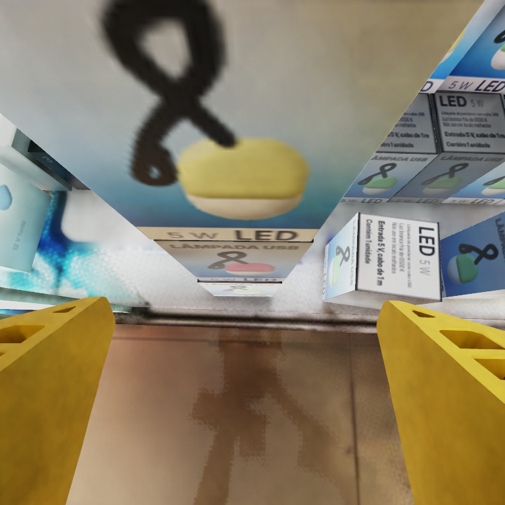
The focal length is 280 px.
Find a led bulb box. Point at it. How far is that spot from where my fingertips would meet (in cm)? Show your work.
Where the fingertips would meet: pixel (245, 307), depth ≈ 9.8 cm
Led bulb box: pixel (459, 152), depth ≈ 22.1 cm
Ahead = object depth - fingertip depth = 22.1 - 9.8 = 12.3 cm
Right of the fingertips ≈ 16.9 cm
Down from the fingertips ≈ -9.9 cm
Total distance = √(ahead² + right² + down²) = √(12.3² + 16.9² + (-9.9)²) = 23.1 cm
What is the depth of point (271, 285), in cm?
20.5
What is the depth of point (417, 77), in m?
0.034
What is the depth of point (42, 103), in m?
0.039
